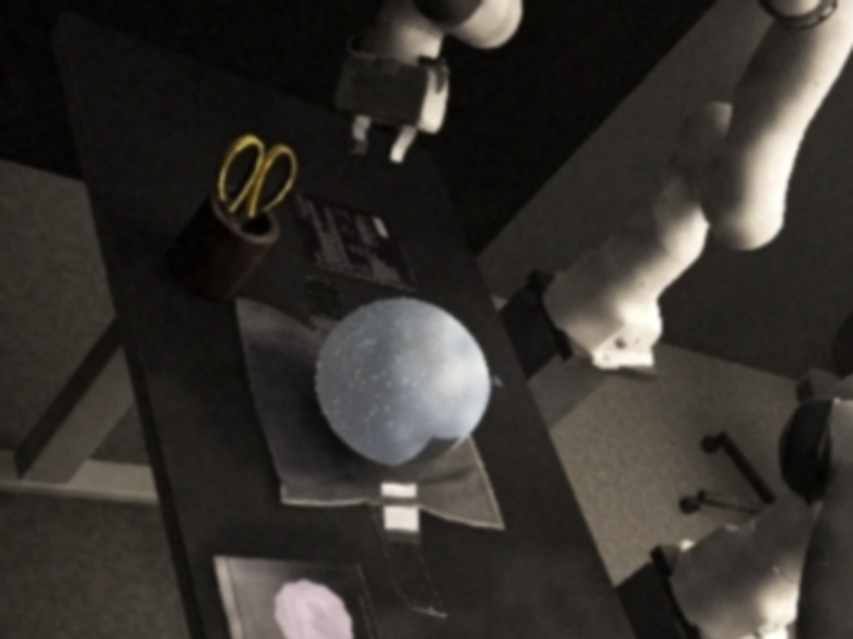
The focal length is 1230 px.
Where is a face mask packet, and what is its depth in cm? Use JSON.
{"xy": [331, 615], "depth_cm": 120.7}
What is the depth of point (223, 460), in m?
1.25
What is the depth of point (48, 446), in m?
1.98
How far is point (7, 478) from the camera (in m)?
2.02
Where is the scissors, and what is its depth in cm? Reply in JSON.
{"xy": [257, 165], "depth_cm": 131.4}
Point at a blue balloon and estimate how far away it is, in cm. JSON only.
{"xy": [408, 392], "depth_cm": 127.5}
